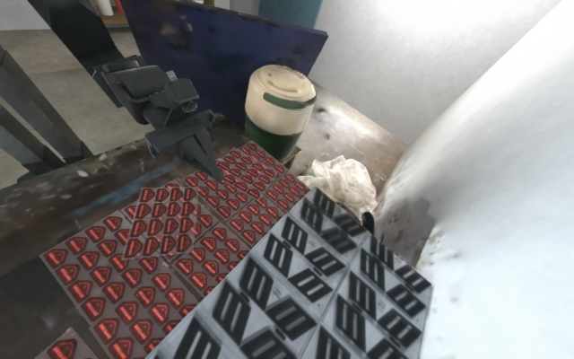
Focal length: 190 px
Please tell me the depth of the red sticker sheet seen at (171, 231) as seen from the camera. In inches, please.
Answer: 15.7
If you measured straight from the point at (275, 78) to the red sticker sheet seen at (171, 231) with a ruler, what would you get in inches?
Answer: 23.5
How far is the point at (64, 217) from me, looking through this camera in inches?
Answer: 14.4
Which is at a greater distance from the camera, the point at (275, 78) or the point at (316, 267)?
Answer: point at (275, 78)
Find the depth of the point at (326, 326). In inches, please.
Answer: 14.4
